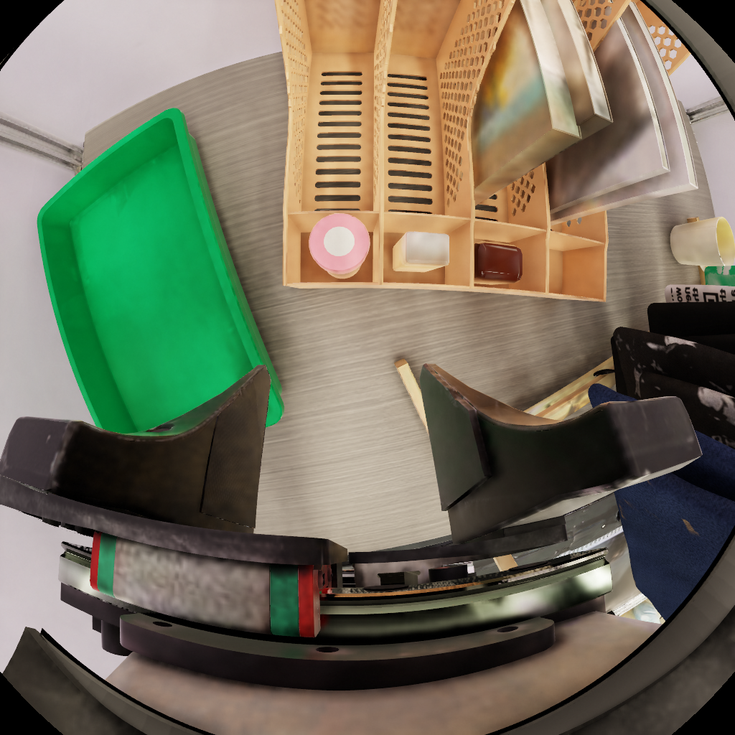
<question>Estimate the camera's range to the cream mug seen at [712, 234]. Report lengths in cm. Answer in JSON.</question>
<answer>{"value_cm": 25.8}</answer>
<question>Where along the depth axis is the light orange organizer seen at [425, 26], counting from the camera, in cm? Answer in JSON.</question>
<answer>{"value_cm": 22.0}</answer>
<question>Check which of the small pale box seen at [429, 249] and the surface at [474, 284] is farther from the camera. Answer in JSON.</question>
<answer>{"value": "surface at [474, 284]"}</answer>
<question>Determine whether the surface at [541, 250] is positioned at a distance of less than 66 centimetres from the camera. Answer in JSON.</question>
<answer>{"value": true}</answer>
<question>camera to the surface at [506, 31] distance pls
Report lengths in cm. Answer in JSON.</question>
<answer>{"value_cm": 14.3}</answer>
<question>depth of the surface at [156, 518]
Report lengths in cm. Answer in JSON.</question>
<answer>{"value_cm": 5.5}</answer>
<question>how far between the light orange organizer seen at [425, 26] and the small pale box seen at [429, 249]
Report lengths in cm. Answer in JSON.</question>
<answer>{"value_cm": 28.6}</answer>
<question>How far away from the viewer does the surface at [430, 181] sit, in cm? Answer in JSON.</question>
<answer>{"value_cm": 32.2}</answer>
